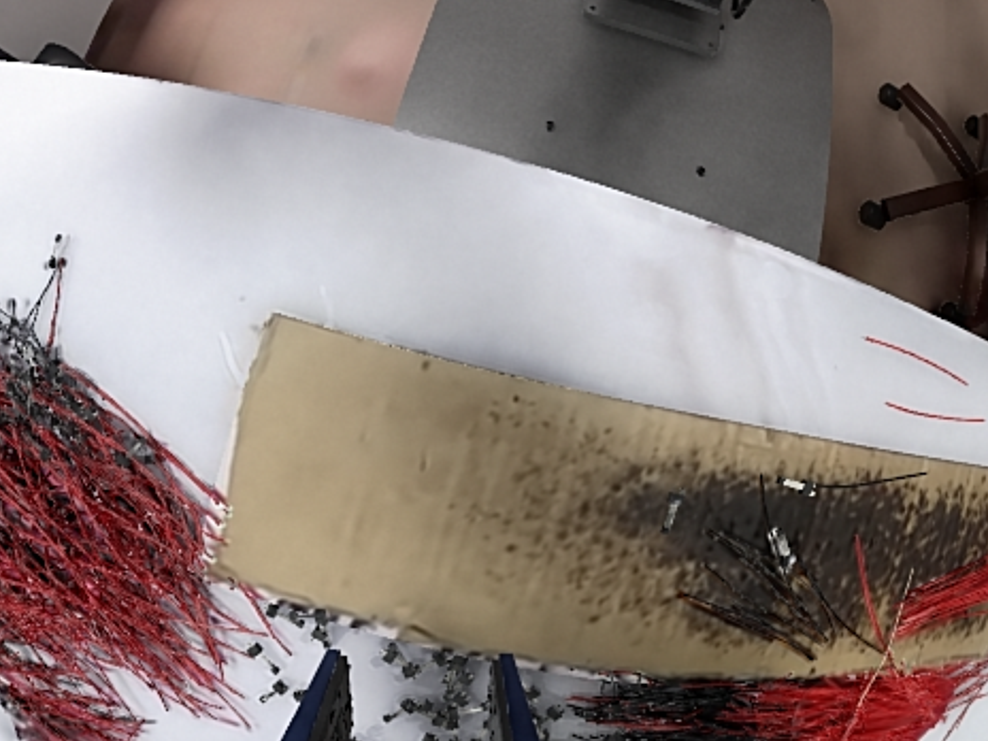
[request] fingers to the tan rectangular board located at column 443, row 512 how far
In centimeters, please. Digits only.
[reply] 7.5
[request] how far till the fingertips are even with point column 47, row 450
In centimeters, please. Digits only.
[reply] 6.1
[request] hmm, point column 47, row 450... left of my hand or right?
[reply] left
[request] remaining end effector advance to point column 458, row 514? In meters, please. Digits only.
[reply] 0.066
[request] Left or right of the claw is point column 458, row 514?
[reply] right
